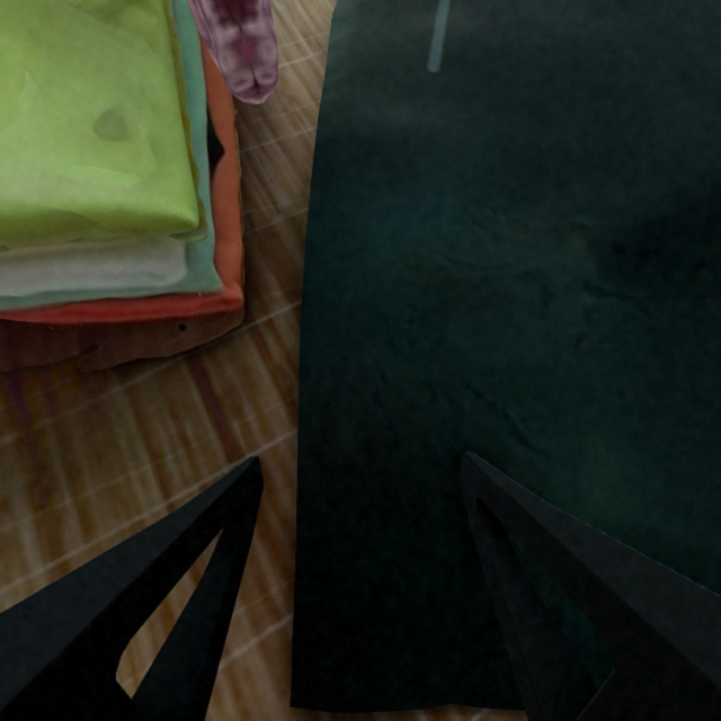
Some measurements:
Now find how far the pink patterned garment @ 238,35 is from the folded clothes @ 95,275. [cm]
10.8
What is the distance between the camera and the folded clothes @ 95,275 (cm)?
10.8
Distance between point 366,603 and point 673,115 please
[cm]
31.2
